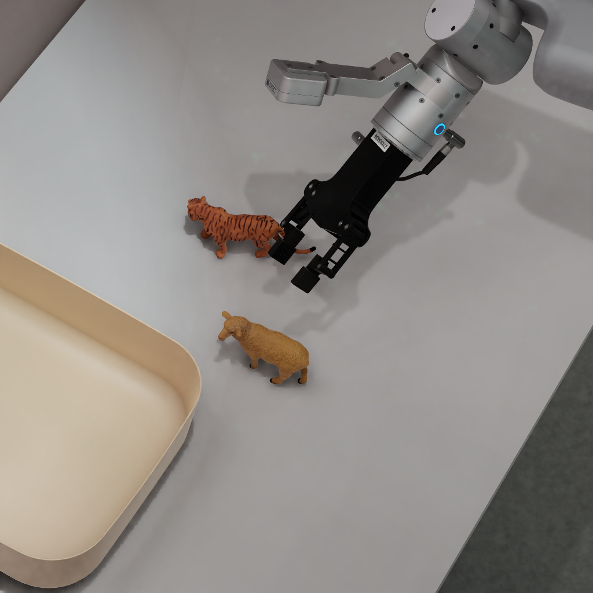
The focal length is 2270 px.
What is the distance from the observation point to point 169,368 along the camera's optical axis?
200.9 centimetres

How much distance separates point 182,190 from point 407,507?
386mm

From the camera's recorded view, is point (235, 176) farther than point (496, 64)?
Yes

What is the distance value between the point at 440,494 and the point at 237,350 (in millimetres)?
229

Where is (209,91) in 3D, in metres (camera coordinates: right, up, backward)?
(-0.085, 0.201, -2.228)

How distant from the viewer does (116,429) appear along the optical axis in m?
2.011

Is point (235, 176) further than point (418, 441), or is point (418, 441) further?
point (235, 176)

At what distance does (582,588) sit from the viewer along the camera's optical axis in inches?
110.82

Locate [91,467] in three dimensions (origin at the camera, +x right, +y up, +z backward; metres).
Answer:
(-0.180, -0.150, -1.988)

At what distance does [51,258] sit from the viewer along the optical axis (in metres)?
2.103

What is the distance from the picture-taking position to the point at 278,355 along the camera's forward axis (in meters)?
2.021

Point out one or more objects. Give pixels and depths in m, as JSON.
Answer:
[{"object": "orange tiger toy", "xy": [217, 217], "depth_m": 2.086}, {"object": "tan animal toy", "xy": [273, 345], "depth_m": 2.021}]

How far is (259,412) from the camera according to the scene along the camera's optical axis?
2.042m

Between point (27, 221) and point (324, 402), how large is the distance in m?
0.330

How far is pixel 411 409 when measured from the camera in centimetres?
206.2

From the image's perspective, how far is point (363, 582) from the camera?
1964 millimetres

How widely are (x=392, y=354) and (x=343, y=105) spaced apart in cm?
28.6
